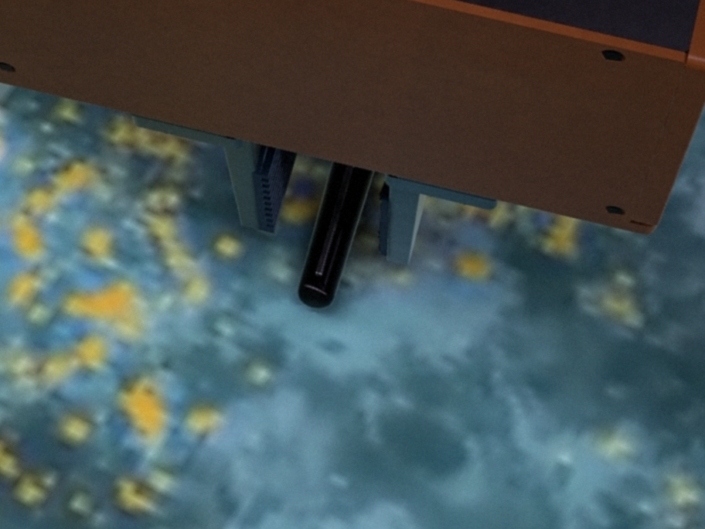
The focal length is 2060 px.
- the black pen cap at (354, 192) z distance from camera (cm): 55.2
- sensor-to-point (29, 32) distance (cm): 43.4
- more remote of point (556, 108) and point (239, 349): point (239, 349)
